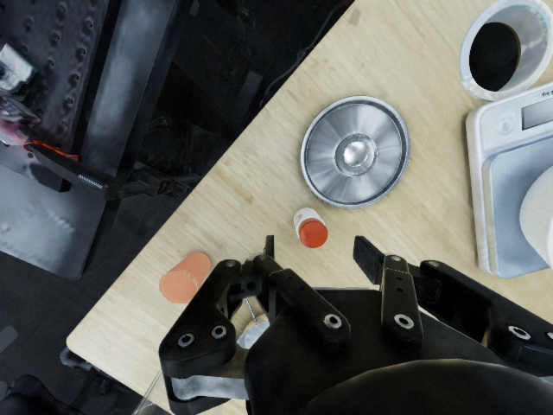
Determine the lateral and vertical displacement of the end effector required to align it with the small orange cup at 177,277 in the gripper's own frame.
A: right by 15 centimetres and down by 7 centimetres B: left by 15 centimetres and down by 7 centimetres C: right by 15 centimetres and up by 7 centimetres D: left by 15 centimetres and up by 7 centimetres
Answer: B
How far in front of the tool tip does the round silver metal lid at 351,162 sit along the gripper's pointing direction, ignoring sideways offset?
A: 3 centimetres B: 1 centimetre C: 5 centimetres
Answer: C
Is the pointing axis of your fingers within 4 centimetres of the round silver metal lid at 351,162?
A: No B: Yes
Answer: A
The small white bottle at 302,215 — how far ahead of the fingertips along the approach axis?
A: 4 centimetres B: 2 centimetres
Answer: A
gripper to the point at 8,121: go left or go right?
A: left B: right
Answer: A
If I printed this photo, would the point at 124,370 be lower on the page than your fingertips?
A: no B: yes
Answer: B
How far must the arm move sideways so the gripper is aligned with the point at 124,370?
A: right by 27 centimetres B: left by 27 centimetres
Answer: B
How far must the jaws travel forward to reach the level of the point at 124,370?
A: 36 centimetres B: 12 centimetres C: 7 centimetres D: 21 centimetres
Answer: C
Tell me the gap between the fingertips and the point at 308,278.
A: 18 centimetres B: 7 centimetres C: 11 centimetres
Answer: C
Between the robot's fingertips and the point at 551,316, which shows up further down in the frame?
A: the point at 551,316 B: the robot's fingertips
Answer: A
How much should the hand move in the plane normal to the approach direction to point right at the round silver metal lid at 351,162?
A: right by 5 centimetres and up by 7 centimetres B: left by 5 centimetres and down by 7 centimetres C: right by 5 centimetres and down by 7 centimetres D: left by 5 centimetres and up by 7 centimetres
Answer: A
